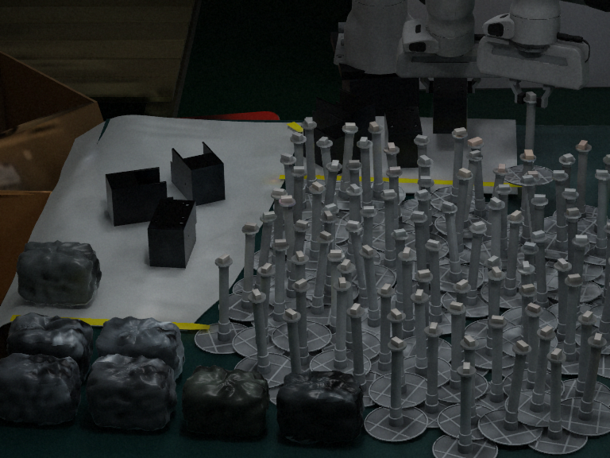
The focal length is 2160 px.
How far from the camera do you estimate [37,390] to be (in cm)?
323.5

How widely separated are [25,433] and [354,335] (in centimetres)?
51.6

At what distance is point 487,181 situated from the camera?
392.2 cm

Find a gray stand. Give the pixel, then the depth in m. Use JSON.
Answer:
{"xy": [529, 101], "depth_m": 3.765}

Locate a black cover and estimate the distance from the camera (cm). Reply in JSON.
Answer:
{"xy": [174, 245], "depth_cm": 364.8}

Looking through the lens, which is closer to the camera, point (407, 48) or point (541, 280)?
point (541, 280)

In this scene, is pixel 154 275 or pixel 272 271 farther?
pixel 154 275

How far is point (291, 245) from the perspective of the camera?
11.804 feet

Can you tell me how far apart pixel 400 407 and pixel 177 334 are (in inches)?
14.86

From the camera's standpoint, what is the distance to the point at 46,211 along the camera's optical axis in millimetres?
3954

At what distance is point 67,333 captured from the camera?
3.335 m

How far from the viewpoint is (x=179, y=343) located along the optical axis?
335.1cm

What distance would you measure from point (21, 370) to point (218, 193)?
745 mm

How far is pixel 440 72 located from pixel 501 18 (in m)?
0.269

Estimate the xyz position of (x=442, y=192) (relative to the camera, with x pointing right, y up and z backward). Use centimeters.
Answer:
(24.8, 6.6, -388.3)

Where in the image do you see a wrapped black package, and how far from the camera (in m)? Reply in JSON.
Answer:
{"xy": [314, 417], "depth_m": 3.175}

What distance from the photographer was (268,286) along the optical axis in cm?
338.4

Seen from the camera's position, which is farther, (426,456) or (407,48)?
(407,48)

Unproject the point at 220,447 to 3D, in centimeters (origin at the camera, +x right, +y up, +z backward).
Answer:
(-12.5, -32.3, -320.4)

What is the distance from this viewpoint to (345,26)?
4.326 m
